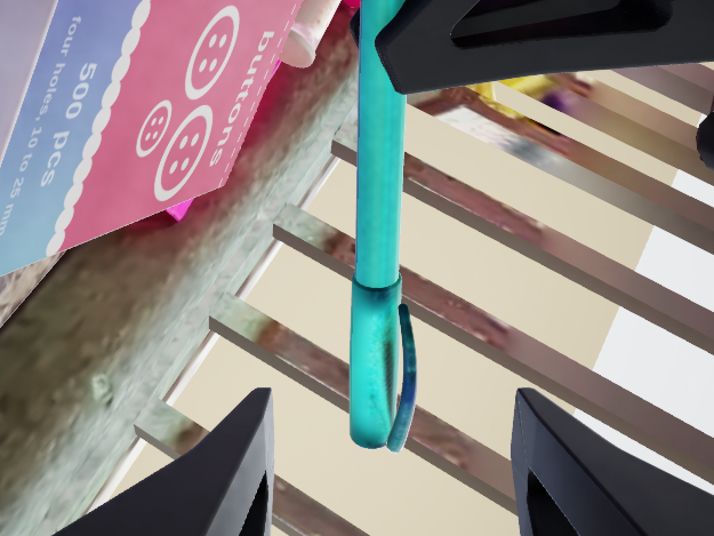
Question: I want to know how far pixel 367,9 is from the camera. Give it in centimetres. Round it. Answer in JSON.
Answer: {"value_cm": 21}

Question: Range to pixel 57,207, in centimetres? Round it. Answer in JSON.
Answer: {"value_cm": 28}

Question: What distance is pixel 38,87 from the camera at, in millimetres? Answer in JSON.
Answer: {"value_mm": 239}

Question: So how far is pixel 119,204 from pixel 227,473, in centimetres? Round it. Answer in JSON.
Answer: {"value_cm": 22}

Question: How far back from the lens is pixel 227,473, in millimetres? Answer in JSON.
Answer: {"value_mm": 121}

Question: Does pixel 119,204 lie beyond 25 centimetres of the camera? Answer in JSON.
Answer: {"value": true}

